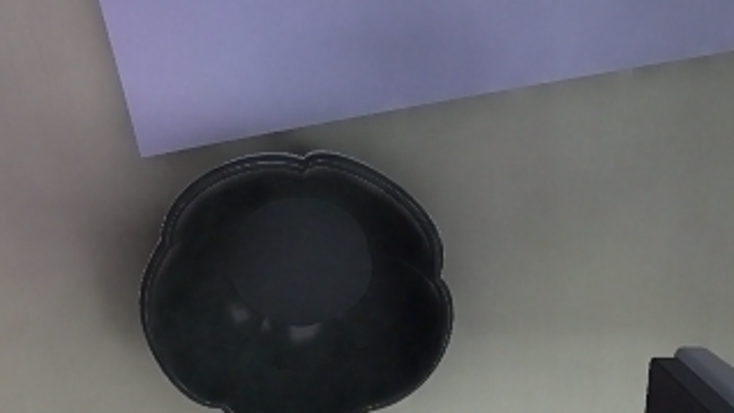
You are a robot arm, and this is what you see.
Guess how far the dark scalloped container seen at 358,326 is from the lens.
20.6 centimeters
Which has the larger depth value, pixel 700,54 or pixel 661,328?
Pixel 661,328
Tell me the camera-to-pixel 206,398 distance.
19.2 centimeters
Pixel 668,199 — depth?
20.5 centimeters
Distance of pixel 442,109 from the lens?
19.5 centimeters
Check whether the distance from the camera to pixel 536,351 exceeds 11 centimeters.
Yep
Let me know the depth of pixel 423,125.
19.6 centimeters
